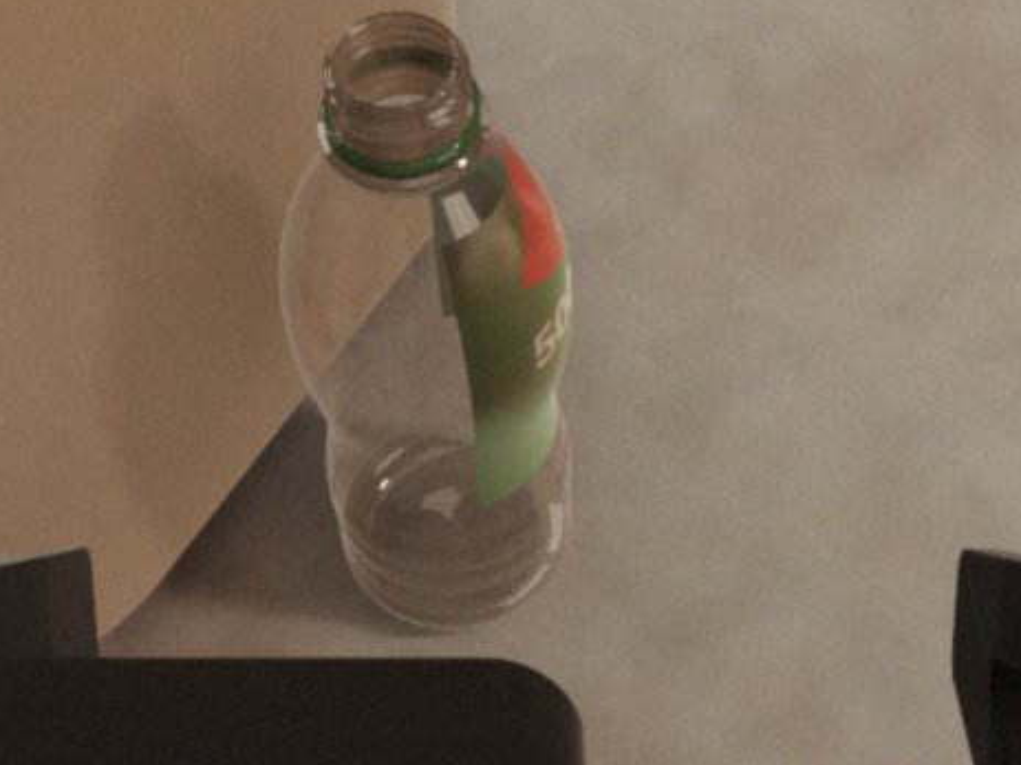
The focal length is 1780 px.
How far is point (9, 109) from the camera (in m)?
0.33
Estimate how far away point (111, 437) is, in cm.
40.9
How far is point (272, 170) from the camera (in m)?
0.42
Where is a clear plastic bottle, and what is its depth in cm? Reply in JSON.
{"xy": [439, 272], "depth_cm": 34.4}
